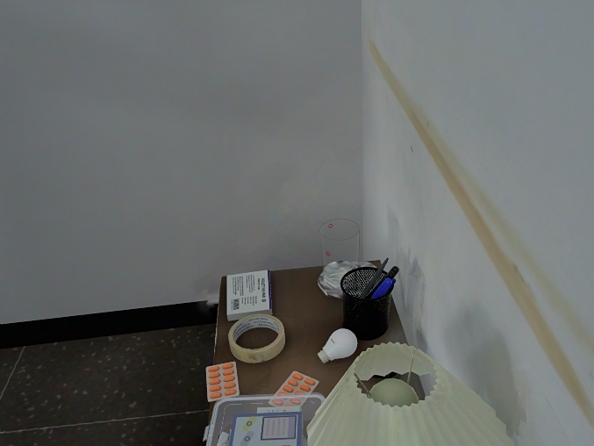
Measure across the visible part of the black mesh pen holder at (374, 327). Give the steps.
True size ≈ 12.4 cm
Opposite edges: (367, 266), (367, 340)
Apparent size = 340 - 266 = 74 px
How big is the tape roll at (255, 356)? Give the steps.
True size ≈ 8.9 cm
Opposite edges: (230, 343), (284, 333)
Apparent size = √((284 - 230)² + (343 - 333)²) = 55 px
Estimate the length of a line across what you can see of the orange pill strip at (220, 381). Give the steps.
True size ≈ 4.7 cm
Opposite edges: (207, 383), (237, 379)
Apparent size = √((237 - 207)² + (383 - 379)²) = 30 px
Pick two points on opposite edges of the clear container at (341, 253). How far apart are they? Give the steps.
True size ≈ 6.6 cm
Opposite edges: (322, 253), (358, 253)
Apparent size = 358 - 322 = 36 px
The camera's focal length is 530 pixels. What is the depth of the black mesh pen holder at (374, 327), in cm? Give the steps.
Depth = focal length × true size / apparent size = 530 × 12.4 / 74 = 88.8 cm
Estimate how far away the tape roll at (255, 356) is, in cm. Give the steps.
Depth = focal length × true size / apparent size = 530 × 8.9 / 55 = 85.8 cm
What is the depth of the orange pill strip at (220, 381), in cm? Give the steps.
Depth = focal length × true size / apparent size = 530 × 4.7 / 30 = 83.0 cm
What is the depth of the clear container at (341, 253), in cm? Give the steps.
Depth = focal length × true size / apparent size = 530 × 6.6 / 36 = 97.2 cm
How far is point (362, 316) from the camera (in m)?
0.882
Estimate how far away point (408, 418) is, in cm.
46.7
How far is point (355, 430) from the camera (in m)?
0.485
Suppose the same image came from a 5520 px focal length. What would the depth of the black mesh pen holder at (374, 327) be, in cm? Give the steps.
Depth = focal length × true size / apparent size = 5520 × 12.4 / 74 = 925.0 cm
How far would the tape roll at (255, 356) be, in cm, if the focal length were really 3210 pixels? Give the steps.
Depth = focal length × true size / apparent size = 3210 × 8.9 / 55 = 519.4 cm
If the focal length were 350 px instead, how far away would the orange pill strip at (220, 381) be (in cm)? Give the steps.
Depth = focal length × true size / apparent size = 350 × 4.7 / 30 = 54.8 cm
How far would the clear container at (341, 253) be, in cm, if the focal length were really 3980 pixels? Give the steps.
Depth = focal length × true size / apparent size = 3980 × 6.6 / 36 = 729.7 cm
